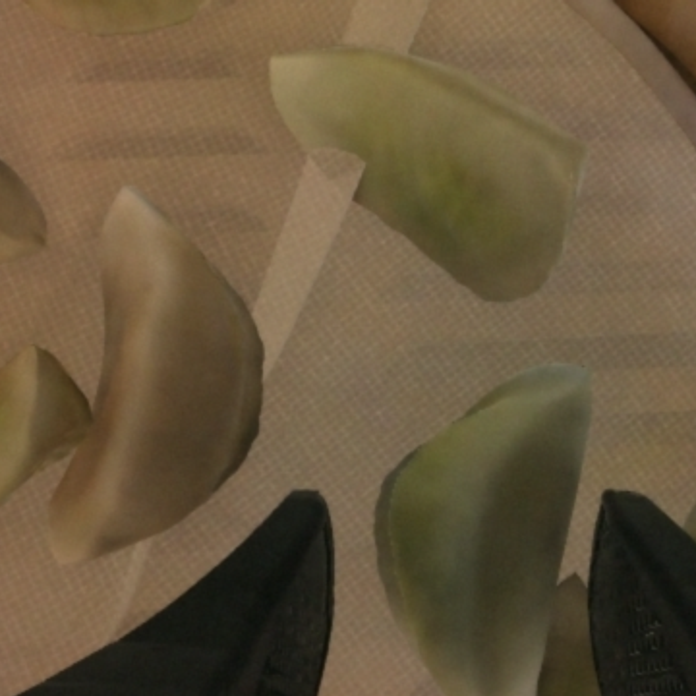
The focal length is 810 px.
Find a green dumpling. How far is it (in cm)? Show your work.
Location: (420, 153)
Edges: (377, 216), (475, 73)
Size in pixels = sqrt((475 - 377)**2 + (216 - 73)**2) = 173 px
Actual size ~ 2.9 cm
Distance = focal length * actual size / size in pixels = 810 * 2.9 / 173 = 13.6 cm
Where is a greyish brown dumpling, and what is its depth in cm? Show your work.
Location: (138, 443)
Edges: (100, 375), (260, 406)
Size in pixels = sqrt((260 - 100)**2 + (406 - 375)**2) = 163 px
Actual size ~ 2.5 cm
Distance = focal length * actual size / size in pixels = 810 * 2.5 / 163 = 12.4 cm
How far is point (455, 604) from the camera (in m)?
0.110
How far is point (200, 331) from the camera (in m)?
0.125
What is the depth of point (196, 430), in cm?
12.1
